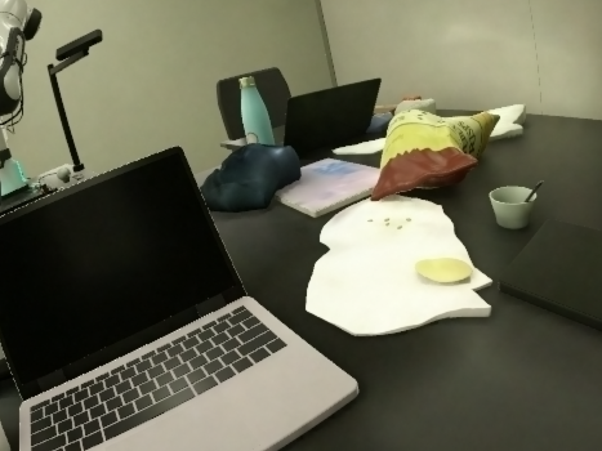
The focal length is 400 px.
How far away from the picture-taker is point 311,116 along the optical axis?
41.67 inches

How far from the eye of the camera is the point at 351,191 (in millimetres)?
734

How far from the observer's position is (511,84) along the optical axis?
3.596ft

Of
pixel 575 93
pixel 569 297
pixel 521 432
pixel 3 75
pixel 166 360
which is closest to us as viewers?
pixel 521 432

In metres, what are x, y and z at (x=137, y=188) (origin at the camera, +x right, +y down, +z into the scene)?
(-0.205, -0.044, 0.471)

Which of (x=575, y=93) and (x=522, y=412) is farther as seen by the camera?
(x=575, y=93)

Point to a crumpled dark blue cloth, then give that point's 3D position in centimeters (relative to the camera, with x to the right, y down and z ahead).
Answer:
(255,179), at (-8.9, -9.0, 78.2)

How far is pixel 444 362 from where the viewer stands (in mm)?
322

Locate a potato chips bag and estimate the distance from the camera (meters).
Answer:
(426, 156), 0.636 meters

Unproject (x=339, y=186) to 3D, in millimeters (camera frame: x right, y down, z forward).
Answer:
(75, -76, 775)

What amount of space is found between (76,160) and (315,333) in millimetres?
1357

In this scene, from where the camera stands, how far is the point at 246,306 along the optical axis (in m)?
0.46

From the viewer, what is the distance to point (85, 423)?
0.31 m

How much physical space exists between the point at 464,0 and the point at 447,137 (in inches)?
31.36

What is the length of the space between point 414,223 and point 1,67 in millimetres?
882

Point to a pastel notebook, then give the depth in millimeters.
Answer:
(324, 191), 766 millimeters

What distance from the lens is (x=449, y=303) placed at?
0.38m

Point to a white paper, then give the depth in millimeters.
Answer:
(357, 268), 501 millimeters

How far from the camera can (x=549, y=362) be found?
28.1cm

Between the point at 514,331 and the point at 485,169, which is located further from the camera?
the point at 485,169

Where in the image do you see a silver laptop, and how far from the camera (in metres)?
[163,355], 0.396 metres

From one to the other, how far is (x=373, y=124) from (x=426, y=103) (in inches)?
7.18
